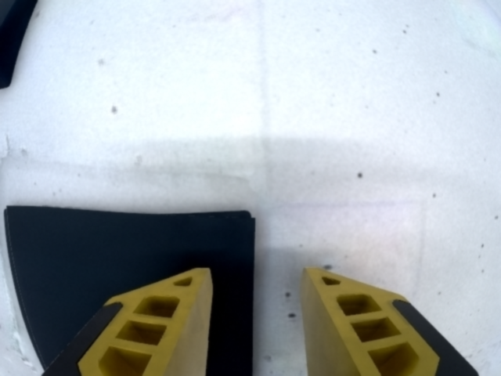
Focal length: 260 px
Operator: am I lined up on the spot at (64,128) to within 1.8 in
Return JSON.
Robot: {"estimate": false}
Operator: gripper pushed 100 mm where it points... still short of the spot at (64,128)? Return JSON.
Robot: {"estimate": false}
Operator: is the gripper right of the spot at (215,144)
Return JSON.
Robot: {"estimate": true}
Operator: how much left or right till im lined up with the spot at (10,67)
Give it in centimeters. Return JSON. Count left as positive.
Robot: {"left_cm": 17}
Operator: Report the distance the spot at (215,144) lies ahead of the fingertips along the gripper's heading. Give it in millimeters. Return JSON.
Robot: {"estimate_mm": 47}
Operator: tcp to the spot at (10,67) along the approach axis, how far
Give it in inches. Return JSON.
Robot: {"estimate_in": 3}
